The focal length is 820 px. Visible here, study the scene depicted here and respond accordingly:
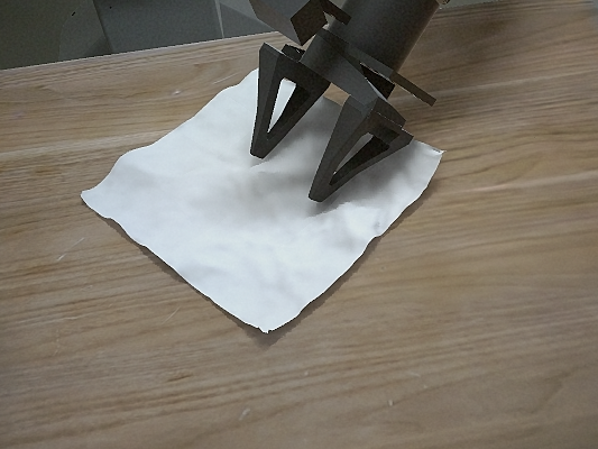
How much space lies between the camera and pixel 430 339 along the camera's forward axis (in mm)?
493

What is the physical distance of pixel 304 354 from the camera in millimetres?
495

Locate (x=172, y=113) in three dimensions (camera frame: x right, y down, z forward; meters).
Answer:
(-0.101, -0.088, 0.656)

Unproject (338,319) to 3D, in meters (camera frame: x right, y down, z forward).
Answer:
(0.024, 0.059, 0.509)

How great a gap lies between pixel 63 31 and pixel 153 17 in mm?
456

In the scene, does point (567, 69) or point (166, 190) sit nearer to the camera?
point (166, 190)

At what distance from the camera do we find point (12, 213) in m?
0.600

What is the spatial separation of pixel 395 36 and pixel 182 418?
274mm

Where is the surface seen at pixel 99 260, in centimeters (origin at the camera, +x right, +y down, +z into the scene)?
(-13.5, 2.5, 56.2)

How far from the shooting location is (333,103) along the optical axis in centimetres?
63.3

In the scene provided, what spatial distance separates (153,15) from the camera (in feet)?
4.263

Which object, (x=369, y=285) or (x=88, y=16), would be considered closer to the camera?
(x=369, y=285)

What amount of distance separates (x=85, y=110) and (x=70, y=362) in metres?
0.240

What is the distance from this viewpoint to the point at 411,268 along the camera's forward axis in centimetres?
52.9

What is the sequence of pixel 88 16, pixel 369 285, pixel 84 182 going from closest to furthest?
pixel 369 285 < pixel 84 182 < pixel 88 16

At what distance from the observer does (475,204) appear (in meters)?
0.559

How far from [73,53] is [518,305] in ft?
4.221

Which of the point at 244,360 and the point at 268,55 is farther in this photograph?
the point at 268,55

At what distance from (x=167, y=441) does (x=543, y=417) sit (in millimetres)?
211

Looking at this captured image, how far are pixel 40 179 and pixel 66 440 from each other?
224mm

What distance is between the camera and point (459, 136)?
1.984 feet

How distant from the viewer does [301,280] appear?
0.521 meters

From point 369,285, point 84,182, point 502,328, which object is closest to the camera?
point 502,328
